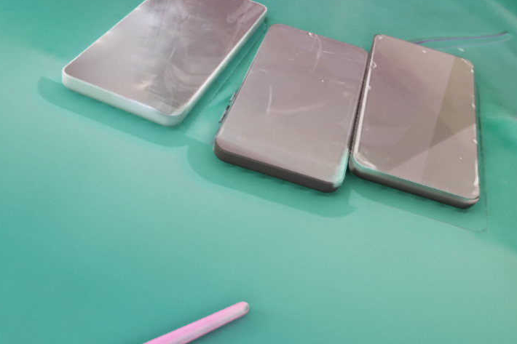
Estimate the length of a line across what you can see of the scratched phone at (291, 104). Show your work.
Physical span ≈ 7.3 cm
Opposite edges: (239, 88), (355, 124)
Span in pixels = √((355 − 239)² + (124 − 88)²) = 121 px
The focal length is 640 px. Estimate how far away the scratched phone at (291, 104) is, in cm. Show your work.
Depth = focal length × physical span / span in pixels = 640 × 7.3 / 121 = 38.6 cm
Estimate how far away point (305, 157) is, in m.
0.354
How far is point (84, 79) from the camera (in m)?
0.366
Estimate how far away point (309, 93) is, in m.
0.400
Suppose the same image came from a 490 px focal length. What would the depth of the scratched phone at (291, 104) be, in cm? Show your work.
Depth = focal length × physical span / span in pixels = 490 × 7.3 / 121 = 29.6 cm
